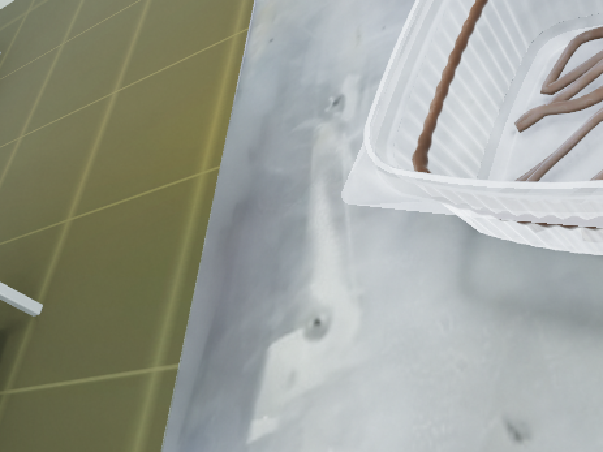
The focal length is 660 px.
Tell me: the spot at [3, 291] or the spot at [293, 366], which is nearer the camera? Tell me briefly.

Closer: the spot at [293, 366]

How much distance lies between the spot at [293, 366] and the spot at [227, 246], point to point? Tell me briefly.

0.075 m or so.

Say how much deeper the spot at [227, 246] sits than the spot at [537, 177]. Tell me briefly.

Just about 0.076 m.

